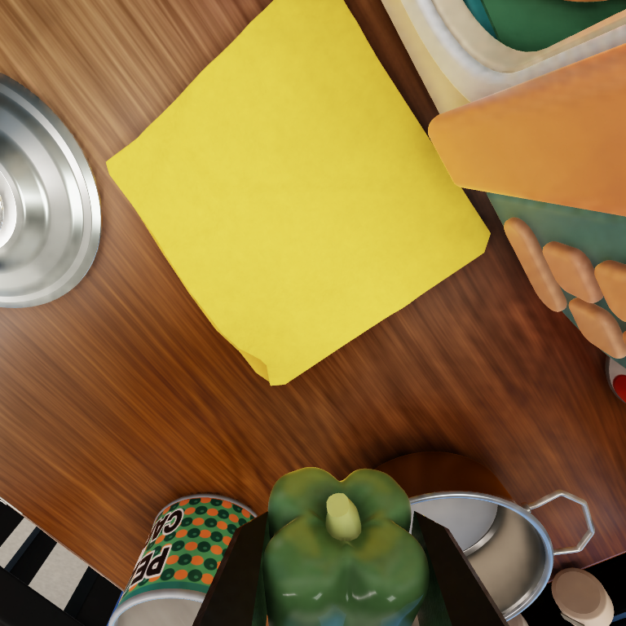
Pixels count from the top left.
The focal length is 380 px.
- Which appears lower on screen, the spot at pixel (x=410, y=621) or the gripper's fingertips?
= the spot at pixel (x=410, y=621)
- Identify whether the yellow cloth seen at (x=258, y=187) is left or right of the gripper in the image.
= left
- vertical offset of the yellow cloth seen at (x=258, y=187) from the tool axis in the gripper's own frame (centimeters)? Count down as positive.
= -10.2
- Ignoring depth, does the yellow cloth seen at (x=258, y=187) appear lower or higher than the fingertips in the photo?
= higher
